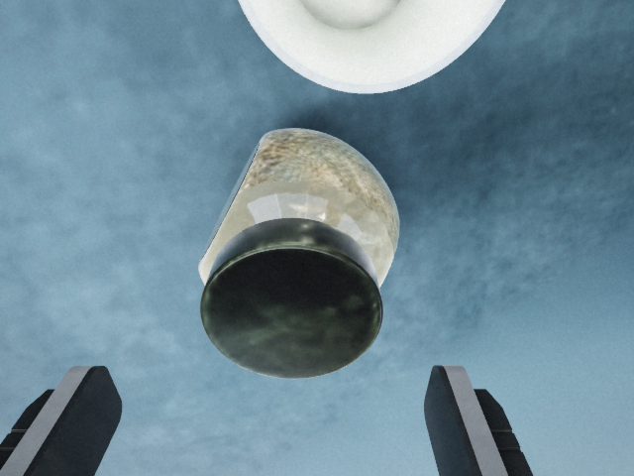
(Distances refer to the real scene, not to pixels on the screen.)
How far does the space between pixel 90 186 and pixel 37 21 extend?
0.081 meters

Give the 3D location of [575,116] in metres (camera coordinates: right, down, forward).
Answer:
(0.133, -0.063, 0.194)

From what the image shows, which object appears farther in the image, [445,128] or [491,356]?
[491,356]

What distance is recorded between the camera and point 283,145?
0.149 meters

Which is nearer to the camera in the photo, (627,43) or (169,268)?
(627,43)

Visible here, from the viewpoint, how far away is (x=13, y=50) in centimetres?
17.6

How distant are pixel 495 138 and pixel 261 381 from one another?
243mm

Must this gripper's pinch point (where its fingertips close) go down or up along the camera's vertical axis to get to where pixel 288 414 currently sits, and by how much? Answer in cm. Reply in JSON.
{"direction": "down", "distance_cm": 11.6}

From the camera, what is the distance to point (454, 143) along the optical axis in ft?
0.661

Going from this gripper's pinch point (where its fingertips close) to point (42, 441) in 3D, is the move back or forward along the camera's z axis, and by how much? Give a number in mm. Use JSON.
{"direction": "back", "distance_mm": 29}

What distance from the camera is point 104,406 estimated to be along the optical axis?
0.320ft

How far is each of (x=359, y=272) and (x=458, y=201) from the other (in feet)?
0.408

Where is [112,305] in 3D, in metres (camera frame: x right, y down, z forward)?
(-0.142, 0.047, 0.261)

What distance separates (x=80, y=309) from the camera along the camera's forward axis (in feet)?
0.861

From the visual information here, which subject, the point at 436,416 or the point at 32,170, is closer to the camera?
the point at 436,416

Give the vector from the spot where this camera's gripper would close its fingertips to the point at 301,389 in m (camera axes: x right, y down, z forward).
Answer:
(0.000, 0.088, 0.203)

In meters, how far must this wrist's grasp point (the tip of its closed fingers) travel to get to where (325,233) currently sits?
0.045

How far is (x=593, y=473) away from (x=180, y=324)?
436mm

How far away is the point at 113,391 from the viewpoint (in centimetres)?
10.2

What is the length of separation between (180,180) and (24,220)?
101 mm

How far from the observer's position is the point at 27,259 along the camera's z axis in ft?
0.786

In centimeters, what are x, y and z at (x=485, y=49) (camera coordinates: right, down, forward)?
(8.0, -8.9, 17.8)

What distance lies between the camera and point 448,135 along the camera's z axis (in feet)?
0.654

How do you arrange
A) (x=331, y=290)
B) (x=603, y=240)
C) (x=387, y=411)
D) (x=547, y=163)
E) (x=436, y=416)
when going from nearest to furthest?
(x=436, y=416) → (x=331, y=290) → (x=547, y=163) → (x=603, y=240) → (x=387, y=411)

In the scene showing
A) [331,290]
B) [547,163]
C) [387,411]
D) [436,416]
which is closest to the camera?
[436,416]

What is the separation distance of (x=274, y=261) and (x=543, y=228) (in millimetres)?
189

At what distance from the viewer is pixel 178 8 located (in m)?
0.168
